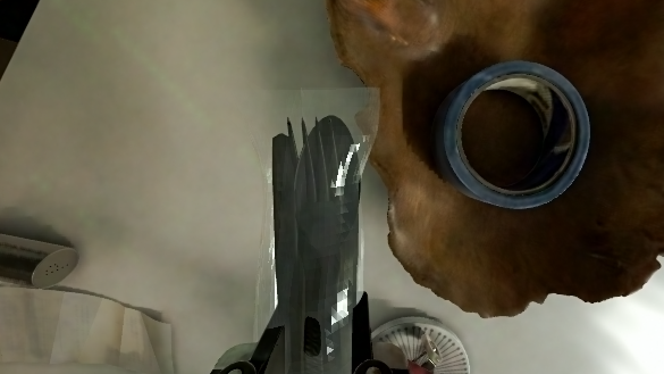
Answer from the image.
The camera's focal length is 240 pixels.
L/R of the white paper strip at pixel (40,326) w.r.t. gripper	Left.
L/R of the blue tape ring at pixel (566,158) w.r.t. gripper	Right.
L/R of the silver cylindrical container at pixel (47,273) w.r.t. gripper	Left.
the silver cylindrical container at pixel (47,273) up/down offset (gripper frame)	2.6 cm down.
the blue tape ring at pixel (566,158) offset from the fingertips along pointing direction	5.0 cm.
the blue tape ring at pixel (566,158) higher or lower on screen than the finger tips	Higher.
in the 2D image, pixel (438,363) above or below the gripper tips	Below.
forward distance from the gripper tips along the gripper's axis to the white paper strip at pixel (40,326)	9.6 cm.
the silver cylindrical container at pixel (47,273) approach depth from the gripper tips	7.4 cm.
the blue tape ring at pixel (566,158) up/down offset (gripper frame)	6.8 cm up.
